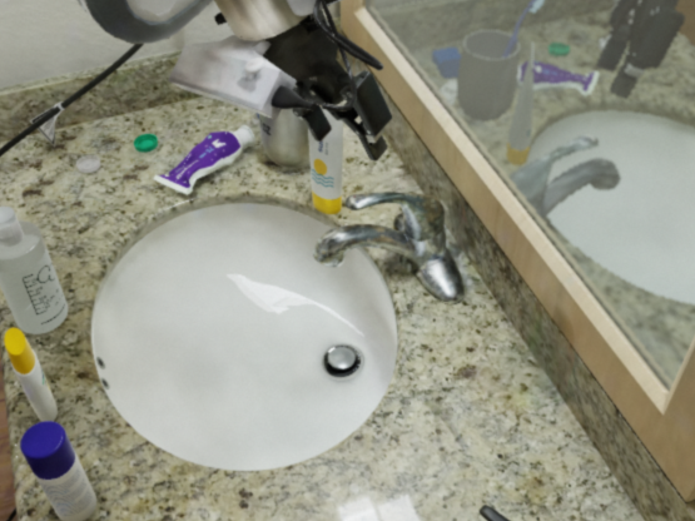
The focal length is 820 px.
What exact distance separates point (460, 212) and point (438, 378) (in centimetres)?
21.8

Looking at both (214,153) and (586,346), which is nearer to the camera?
(586,346)

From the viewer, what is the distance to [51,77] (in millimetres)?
1163

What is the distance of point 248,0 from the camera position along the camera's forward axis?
66.4cm

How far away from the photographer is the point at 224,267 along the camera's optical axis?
1.143 m

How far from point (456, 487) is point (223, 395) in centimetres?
35.1

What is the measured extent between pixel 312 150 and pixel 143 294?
29.3 cm

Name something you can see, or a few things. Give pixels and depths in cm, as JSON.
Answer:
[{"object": "clear plastic bottle", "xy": [28, 262], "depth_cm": 85.5}, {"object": "faucet", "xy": [427, 217], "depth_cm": 93.0}, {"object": "black cable", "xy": [114, 65], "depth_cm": 107.2}, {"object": "lotion bottle", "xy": [50, 456], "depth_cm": 68.9}]

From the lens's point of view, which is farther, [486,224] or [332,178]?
[332,178]

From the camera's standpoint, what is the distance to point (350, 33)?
120.0cm

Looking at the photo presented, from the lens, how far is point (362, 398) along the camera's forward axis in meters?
1.045

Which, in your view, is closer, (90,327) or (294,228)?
(90,327)

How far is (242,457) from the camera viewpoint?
944 millimetres

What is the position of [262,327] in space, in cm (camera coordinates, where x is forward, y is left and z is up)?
(111.6, 11.6, -9.1)

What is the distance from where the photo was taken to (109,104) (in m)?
1.205

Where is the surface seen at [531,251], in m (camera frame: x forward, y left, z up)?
(0.834, -0.188, 0.010)

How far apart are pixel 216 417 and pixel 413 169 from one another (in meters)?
0.414

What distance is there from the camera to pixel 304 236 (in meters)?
1.132
